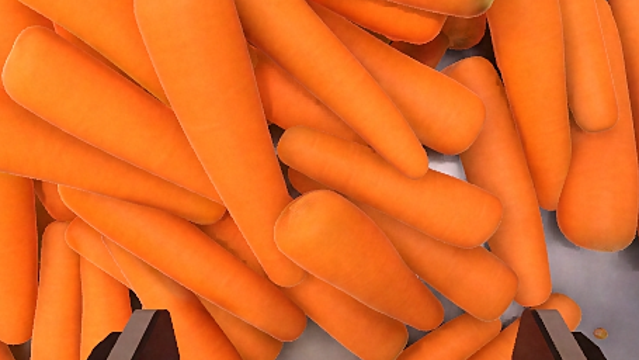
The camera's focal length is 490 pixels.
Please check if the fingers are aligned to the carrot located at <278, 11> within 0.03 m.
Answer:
no
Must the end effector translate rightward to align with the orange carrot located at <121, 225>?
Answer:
no
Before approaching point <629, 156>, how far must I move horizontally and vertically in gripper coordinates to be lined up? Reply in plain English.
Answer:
Aligning the claw with point <629, 156> in the gripper's frame takes 18 cm to the right and 3 cm down.
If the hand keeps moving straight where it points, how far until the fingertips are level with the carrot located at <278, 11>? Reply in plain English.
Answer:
Along the tool axis, the carrot located at <278, 11> sits beyond the tool tip by 17 cm.
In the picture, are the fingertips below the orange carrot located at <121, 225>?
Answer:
Yes.
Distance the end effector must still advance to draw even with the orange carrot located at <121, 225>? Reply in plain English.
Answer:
The approach depth from the fingertips to the orange carrot located at <121, 225> is about 17 cm.
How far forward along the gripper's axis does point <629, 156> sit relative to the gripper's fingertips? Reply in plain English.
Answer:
The forward offset of point <629, 156> from the gripper's fingertips along the tool axis is 19 cm.
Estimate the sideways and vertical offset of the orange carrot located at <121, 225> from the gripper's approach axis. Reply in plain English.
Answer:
Aligning the claw with the orange carrot located at <121, 225> in the gripper's frame takes 14 cm to the left and 7 cm down.
